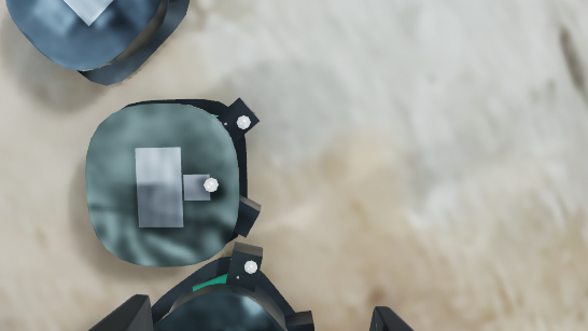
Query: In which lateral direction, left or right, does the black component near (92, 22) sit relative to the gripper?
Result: Left
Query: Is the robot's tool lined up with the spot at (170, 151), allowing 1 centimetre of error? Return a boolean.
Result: False
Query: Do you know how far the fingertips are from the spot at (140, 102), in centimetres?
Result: 5.9 centimetres
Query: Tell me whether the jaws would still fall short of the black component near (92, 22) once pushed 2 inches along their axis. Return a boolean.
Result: False
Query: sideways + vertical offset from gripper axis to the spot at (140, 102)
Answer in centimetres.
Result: Left by 3.0 centimetres and up by 3.2 centimetres
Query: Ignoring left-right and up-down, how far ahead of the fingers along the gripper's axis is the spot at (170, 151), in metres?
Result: 0.018 metres
